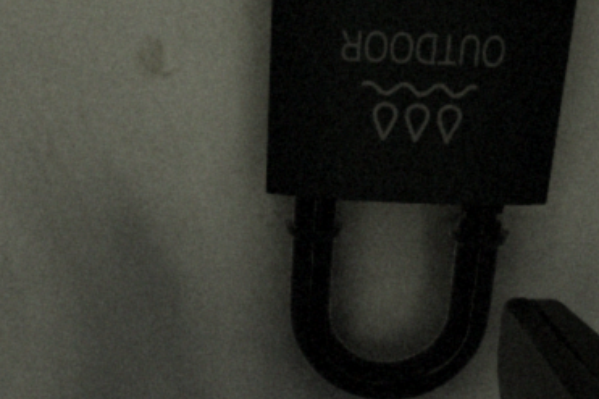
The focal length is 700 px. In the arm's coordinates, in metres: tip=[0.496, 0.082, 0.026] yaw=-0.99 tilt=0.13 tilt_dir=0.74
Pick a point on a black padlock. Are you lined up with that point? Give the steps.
Black padlock: pixel (454, 41)
Where the gripper would land: (266, 262)
Offset right in the image ~ 0.033 m
Offset up in the image ~ 0.049 m
Image right, in the arm's axes = (cos(yaw), sin(yaw)) = (cos(-0.99), sin(-0.99)) = (0.549, -0.836)
Image up, in the arm's axes = (-sin(yaw), cos(yaw)) = (0.836, 0.549)
Move = offset right * image right + offset up * image up = 0.033 * (0.549, -0.836) + 0.049 * (0.836, 0.549) = (0.059, -0.001) m
Target = tip + move = (0.496, 0.082) + (0.059, -0.001) = (0.555, 0.081) m
Length of the move = sqrt(0.059**2 + (-0.001)**2) = 0.059 m
Lined up (within 0.02 m)? 0.059 >= 0.02, so no
